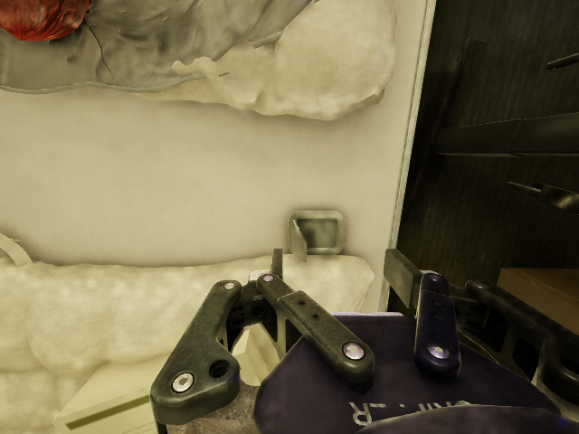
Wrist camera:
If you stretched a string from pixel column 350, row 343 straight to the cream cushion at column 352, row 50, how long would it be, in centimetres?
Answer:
15.1
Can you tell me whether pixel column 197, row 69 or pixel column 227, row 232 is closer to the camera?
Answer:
pixel column 197, row 69
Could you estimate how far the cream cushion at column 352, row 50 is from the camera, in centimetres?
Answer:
13.5
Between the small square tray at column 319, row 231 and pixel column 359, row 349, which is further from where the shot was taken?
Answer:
small square tray at column 319, row 231
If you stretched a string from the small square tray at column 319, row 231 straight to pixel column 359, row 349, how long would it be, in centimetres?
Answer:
15.4
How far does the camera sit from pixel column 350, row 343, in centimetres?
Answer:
7.2
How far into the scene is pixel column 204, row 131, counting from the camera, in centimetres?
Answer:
20.0
